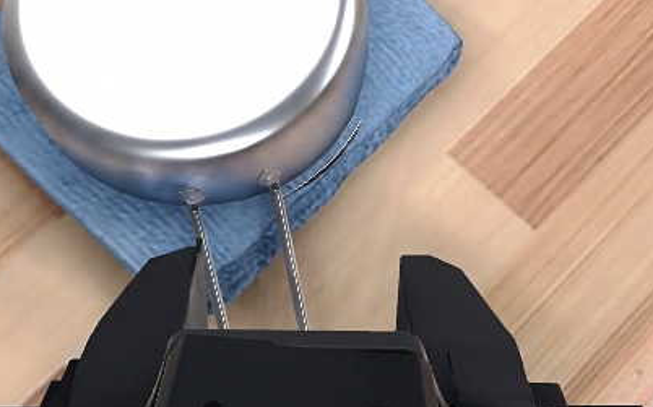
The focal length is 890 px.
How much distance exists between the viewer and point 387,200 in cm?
23.4

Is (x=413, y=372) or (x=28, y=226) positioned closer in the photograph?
(x=413, y=372)

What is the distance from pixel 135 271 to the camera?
0.721 ft

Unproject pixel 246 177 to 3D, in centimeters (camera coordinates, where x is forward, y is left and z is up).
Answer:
(21.5, 1.9, 0.6)

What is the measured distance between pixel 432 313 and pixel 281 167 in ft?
0.29

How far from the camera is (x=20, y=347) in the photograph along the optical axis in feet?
0.74

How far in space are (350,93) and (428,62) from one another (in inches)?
1.05

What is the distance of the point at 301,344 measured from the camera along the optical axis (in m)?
0.09

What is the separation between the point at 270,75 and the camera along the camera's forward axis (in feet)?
0.68

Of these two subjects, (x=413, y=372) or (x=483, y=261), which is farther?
(x=483, y=261)

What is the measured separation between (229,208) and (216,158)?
0.03 metres

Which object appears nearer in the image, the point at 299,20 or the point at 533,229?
the point at 299,20

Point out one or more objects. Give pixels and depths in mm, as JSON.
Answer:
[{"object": "silver metal pan", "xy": [179, 42], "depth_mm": 210}]

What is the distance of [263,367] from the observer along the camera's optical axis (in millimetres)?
90

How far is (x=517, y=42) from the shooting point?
24.6cm

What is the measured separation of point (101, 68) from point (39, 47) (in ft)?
0.05

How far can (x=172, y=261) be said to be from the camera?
0.16 metres

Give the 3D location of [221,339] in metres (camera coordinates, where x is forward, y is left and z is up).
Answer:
(0.094, 0.011, -0.014)
